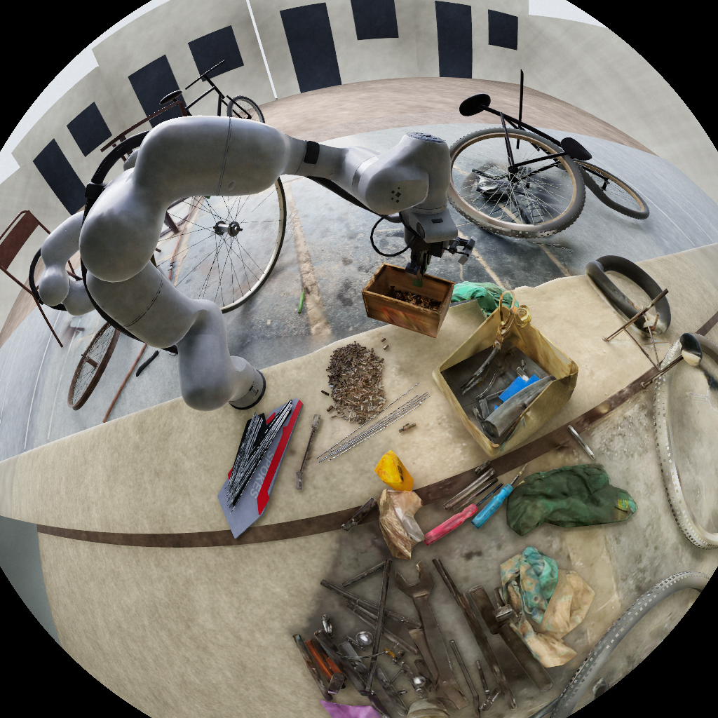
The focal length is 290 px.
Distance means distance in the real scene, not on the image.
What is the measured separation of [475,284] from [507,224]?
557mm

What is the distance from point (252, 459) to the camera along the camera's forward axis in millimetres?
591

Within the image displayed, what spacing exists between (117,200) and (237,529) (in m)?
0.635

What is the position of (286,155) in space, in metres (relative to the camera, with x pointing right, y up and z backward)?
(-0.098, 0.276, -0.310)

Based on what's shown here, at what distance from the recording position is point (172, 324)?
394 millimetres

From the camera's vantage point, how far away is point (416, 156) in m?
0.359

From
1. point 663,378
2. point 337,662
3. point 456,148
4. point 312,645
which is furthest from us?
point 456,148

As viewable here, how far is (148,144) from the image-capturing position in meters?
0.188

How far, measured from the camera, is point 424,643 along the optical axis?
1.172 ft

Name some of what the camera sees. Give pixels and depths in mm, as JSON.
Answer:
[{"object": "bicycle", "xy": [577, 171], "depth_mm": 866}, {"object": "grey tyred wheel", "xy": [665, 449], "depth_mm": 399}, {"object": "yellowish tool box", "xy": [546, 400], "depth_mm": 508}, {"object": "dark green cloth", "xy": [566, 486], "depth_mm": 452}, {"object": "crumpled cloth", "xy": [573, 597], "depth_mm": 330}]

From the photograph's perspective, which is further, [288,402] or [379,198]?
[288,402]

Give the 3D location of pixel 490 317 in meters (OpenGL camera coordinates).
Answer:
(0.293, 0.091, -0.587)

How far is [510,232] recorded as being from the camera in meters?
1.001

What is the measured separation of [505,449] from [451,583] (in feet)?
0.961

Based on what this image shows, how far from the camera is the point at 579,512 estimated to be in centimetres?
41.7

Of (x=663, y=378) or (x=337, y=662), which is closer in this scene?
(x=337, y=662)

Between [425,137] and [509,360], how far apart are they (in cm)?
50.6

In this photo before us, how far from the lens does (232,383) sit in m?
0.512
